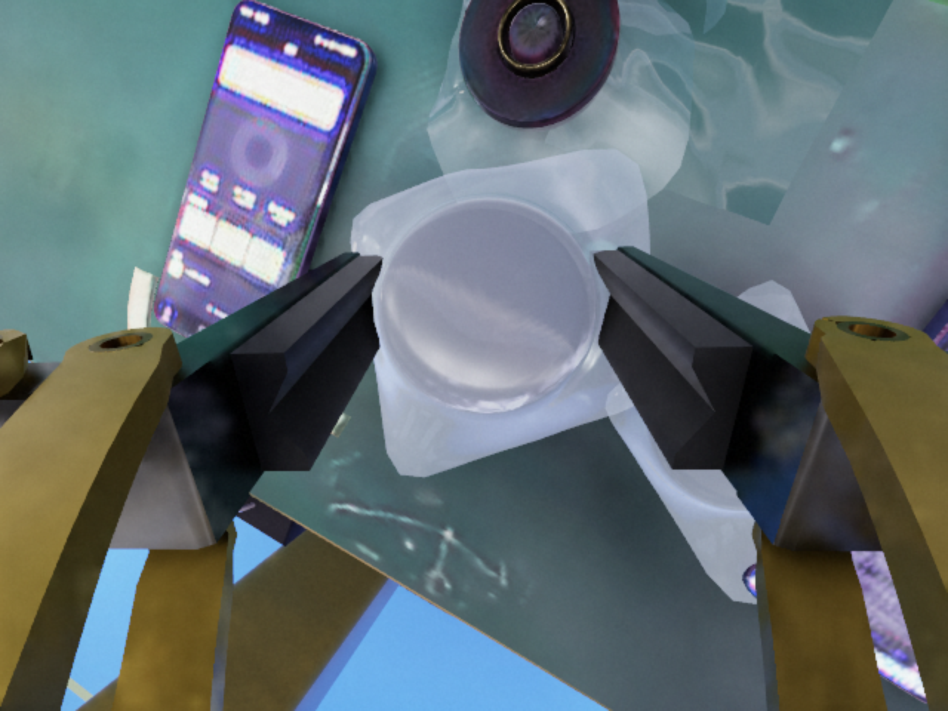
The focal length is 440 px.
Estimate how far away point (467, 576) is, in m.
0.207
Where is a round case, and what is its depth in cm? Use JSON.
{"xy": [498, 265], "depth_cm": 10.6}
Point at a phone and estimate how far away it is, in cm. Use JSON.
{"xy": [236, 181], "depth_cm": 20.5}
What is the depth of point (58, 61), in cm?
23.1
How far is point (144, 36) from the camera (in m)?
0.217
